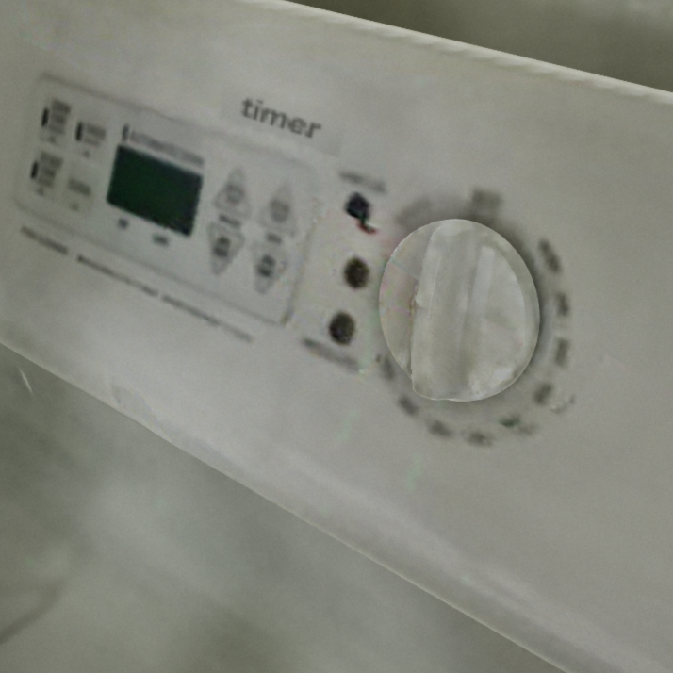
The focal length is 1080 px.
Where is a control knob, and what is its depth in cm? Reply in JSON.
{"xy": [483, 339], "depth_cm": 29.1}
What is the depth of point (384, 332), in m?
0.312
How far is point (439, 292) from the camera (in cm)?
28.5
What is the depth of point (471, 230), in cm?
29.2
